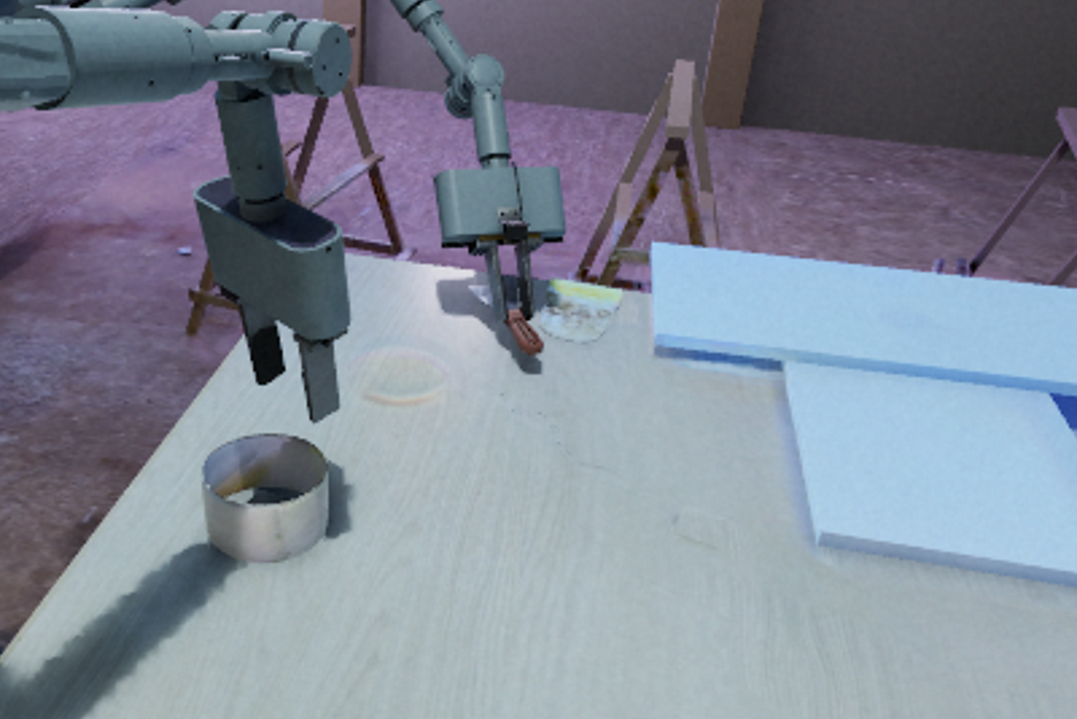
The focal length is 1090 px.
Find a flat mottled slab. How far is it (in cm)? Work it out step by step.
Position in the image: (580, 313)
Edges: (544, 306), (610, 317)
Apparent span = √((610 − 544)² + (317 − 306)²) = 67 px
Physical span ≈ 8.7 cm
Distance = focal length × physical span ÷ apparent span = 1090 × 8.7 ÷ 67 = 141.5 cm
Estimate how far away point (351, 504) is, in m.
1.041
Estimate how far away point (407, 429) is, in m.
1.162
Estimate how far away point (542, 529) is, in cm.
102.4
